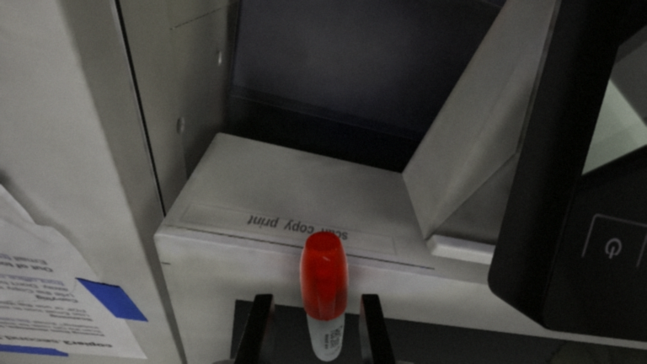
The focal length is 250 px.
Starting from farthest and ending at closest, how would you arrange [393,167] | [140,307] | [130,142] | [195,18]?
[393,167] > [140,307] > [195,18] > [130,142]

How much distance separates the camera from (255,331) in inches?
3.55

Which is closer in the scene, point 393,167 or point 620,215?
point 620,215

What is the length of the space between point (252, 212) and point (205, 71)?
125 mm

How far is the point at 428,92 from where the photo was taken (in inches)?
9.26

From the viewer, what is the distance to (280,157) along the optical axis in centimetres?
17.2

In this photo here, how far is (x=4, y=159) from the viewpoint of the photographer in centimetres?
10.5

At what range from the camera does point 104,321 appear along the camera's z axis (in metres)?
0.210

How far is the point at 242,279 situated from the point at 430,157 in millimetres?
134

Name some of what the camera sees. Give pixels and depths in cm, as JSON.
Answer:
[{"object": "red marker", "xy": [330, 337], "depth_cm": 14.1}]

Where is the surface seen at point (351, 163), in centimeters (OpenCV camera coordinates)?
(2.1, -1.4, 18.9)

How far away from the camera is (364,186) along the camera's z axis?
173 millimetres

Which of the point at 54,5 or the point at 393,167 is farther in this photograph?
the point at 393,167

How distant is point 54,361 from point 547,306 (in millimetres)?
454

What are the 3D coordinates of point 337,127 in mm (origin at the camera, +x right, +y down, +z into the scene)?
(13, -52, 242)

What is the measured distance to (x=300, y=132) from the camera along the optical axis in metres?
0.245

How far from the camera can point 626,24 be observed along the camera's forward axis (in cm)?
6.7

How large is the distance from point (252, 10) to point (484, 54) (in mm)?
172
